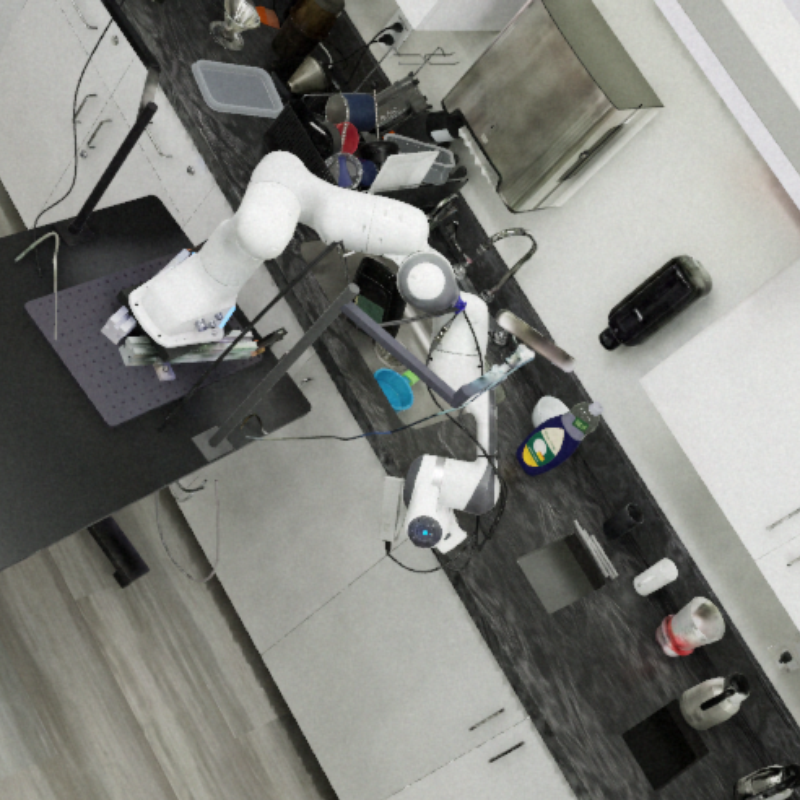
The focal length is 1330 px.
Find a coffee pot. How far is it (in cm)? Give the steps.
Position in the image: (708, 698)
Edges: (683, 716), (749, 683)
Apparent size = sqrt((749 - 683)^2 + (716 - 683)^2) = 74 px
Actual size: about 17.1 cm
Depth = focal length * actual size / apparent size = 1330 * 17.1 / 74 = 307.3 cm
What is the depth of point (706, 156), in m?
2.923
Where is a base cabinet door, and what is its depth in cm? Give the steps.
Position in the image: (391, 726)
Edges: (339, 593), (439, 767)
Apparent size = sqrt((439 - 339)^2 + (767 - 593)^2) = 201 px
Actual size: about 46.5 cm
Depth = focal length * actual size / apparent size = 1330 * 46.5 / 201 = 307.7 cm
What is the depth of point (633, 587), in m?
3.171
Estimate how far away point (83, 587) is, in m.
3.355
